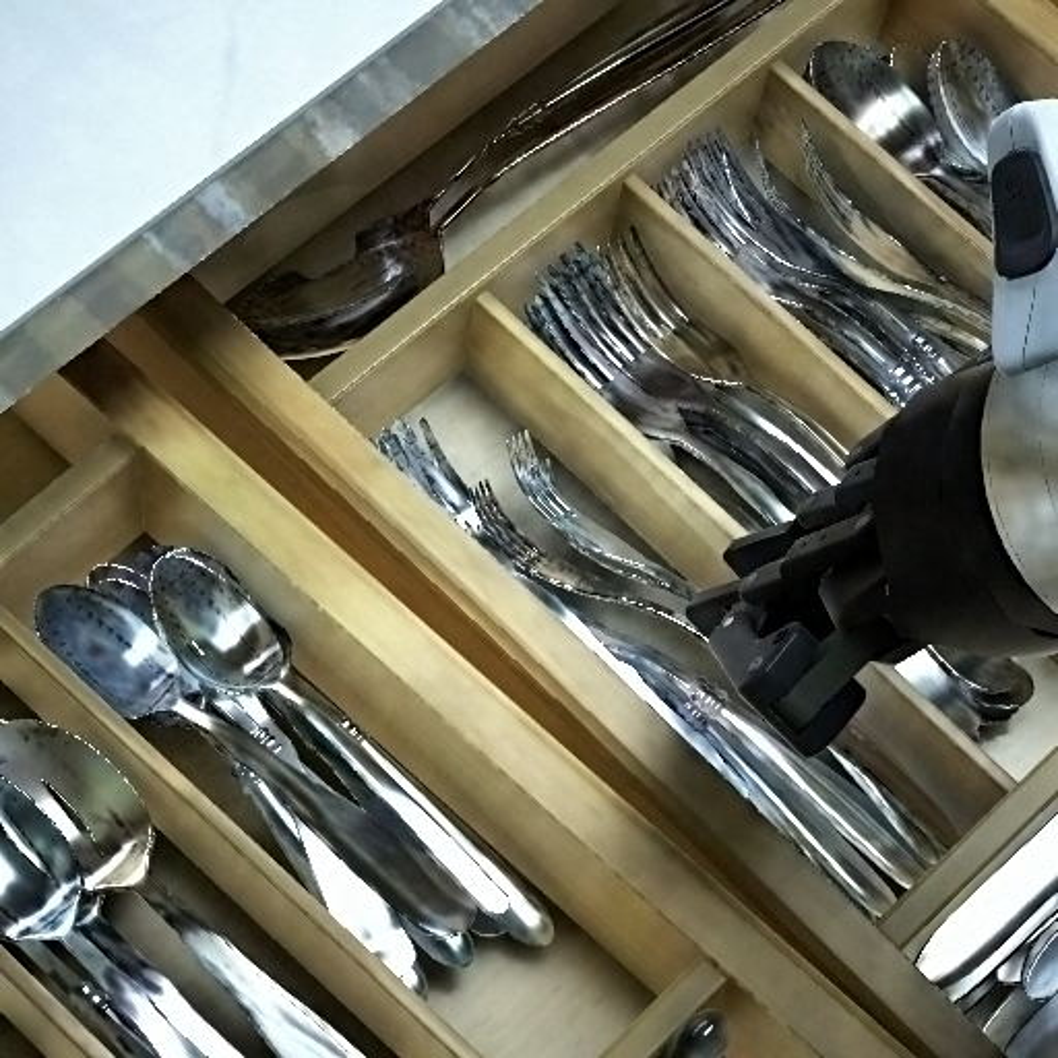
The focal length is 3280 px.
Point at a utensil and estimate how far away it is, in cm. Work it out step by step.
Pixel: (368, 850)
Endpoints: (41, 592), (456, 937)
Apparent span = sqrt((456 - 41)**2 + (937 - 592)**2) = 540 px
Physical span ~ 15.7 cm
Depth = focal length * physical span / apparent span = 3280 * 15.7 / 540 = 95.4 cm
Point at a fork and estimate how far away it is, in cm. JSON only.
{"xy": [525, 556], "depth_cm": 98.1}
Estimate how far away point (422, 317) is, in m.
0.99
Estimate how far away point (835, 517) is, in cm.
88.5
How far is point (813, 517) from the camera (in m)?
0.89
